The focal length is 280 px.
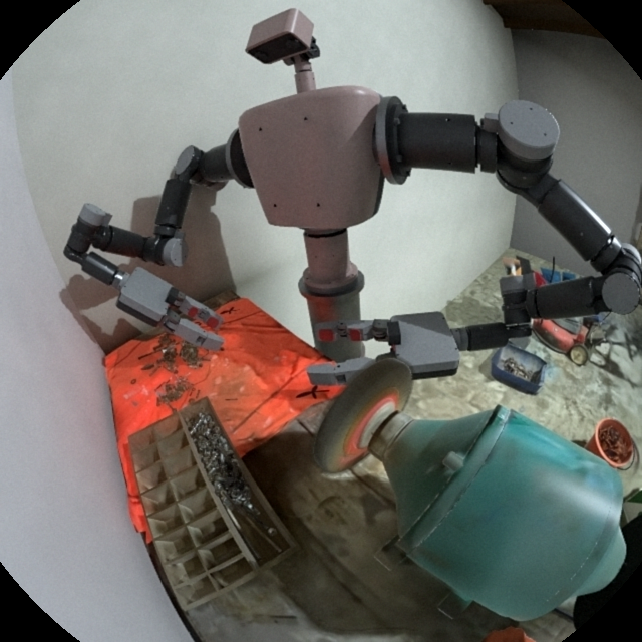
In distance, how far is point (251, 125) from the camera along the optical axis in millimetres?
424

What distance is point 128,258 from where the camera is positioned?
2.262 ft

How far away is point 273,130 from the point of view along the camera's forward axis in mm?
410

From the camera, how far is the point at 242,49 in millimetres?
574

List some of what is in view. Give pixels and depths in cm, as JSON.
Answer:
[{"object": "blue tub", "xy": [506, 353], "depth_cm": 173.2}, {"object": "bench grinder wheel", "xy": [387, 378], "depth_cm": 27.4}, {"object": "teal bench grinder", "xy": [483, 496], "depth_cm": 14.5}, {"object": "wooden compartment tray", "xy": [169, 451], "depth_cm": 43.6}, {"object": "orange bucket", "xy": [609, 422], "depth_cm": 83.6}]

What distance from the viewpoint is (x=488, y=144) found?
11.64 inches

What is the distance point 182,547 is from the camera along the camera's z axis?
29.4 centimetres

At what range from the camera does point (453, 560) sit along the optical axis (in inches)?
5.38

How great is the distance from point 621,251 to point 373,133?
0.461m

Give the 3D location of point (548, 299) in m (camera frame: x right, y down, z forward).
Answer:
(0.389, -0.037, 0.361)

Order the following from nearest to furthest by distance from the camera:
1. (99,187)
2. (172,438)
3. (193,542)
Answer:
(193,542)
(172,438)
(99,187)

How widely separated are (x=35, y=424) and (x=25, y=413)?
0.077 feet

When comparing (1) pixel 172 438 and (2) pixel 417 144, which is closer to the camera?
(2) pixel 417 144

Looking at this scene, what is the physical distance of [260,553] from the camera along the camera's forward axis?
0.296 m

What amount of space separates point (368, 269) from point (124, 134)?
1.245m

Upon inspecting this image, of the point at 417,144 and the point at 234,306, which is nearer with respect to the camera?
the point at 417,144

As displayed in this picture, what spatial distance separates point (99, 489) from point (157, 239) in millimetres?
589

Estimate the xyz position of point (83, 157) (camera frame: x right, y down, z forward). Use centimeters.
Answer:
(-65.8, -45.2, 46.8)
